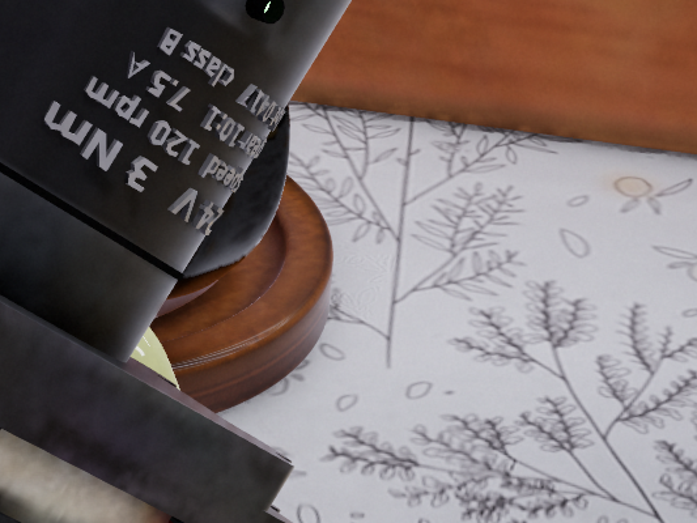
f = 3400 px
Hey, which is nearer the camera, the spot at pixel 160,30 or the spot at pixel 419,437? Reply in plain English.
I'd say the spot at pixel 160,30.
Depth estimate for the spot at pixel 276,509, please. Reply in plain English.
Estimated at 37 cm.
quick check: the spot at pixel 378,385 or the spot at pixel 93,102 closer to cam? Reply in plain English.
The spot at pixel 93,102 is in front.
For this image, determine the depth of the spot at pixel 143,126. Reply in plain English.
33 cm.
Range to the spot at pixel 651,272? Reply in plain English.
Estimated at 71 cm.
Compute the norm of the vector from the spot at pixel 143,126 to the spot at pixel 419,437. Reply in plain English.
Estimated: 33 cm.
